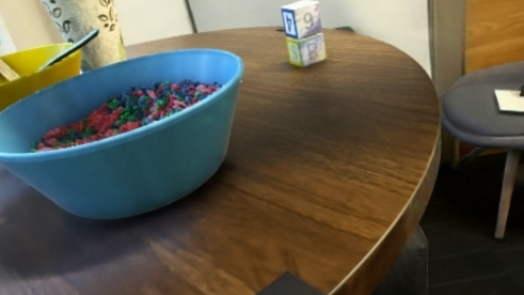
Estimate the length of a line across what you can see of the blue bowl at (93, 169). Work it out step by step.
Physical size ≈ 13.1 cm
Edges: (14, 173), (235, 105)
Apparent size = √((235 - 14)² + (173 - 105)²) = 231 px
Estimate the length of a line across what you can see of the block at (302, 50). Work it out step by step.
Physical size ≈ 3.9 cm
Edges: (288, 53), (324, 47)
Apparent size = √((324 - 288)² + (53 - 47)²) = 36 px
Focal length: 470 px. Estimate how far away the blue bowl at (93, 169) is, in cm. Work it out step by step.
Distance = focal length · physical size / apparent size = 470 · 13.1 / 231 = 26.7 cm
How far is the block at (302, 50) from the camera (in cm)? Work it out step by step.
Distance = focal length · physical size / apparent size = 470 · 3.9 / 36 = 50.9 cm
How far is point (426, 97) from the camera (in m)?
0.361
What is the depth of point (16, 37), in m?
1.641
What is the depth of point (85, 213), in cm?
28.6
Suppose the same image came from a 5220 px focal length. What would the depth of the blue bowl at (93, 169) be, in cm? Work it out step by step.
Distance = focal length · physical size / apparent size = 5220 · 13.1 / 231 = 296.0 cm
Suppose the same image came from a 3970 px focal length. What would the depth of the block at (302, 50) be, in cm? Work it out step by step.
Distance = focal length · physical size / apparent size = 3970 · 3.9 / 36 = 430.1 cm
